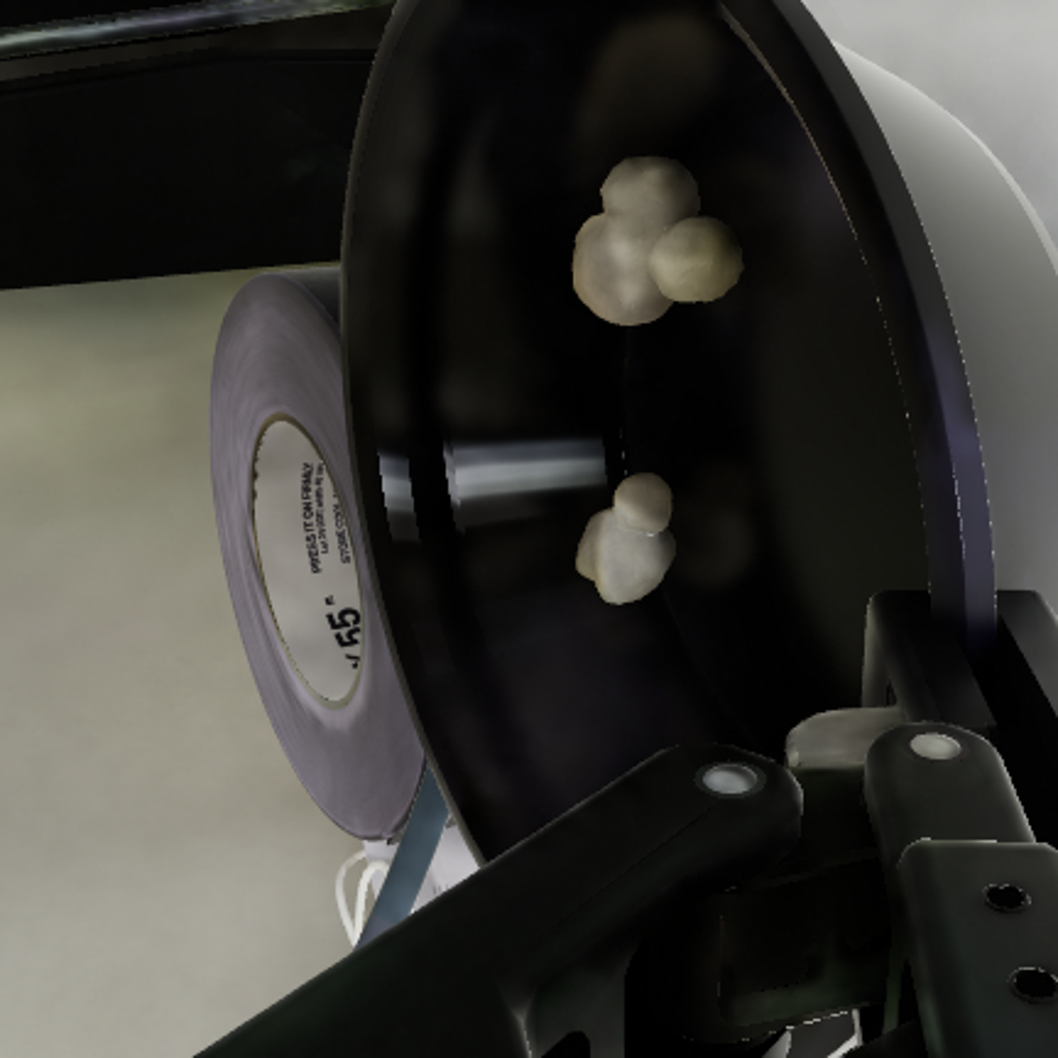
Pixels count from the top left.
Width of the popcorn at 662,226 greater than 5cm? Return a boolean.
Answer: False
